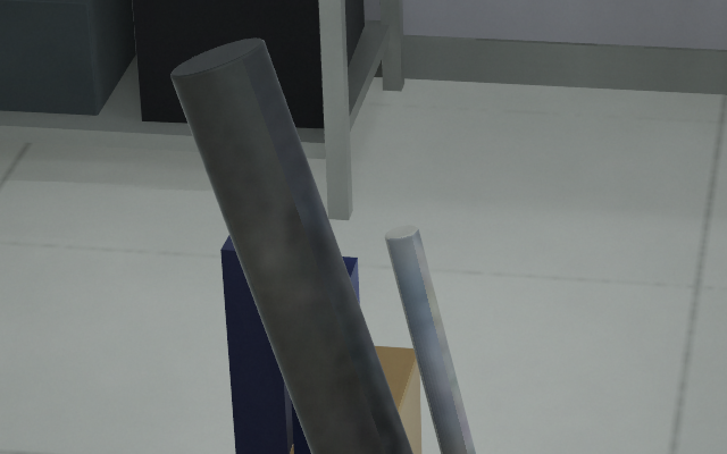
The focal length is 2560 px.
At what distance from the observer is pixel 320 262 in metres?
1.562

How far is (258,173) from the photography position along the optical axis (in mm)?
1538

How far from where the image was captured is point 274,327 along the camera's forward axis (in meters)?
1.574

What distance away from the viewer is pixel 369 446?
1.590 meters

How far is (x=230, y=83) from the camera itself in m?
1.523

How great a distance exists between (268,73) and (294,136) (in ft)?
0.142

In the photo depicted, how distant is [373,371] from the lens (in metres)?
1.590

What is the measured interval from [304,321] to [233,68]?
0.163 m

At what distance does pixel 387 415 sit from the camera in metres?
1.597

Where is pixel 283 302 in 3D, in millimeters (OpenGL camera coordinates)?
(-49, -46, -1562)

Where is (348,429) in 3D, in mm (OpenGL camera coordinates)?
(-9, -125, -1584)

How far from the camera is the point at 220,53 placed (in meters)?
1.553

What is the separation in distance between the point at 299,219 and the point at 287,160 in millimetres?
37

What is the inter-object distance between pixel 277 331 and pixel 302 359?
0.89 inches
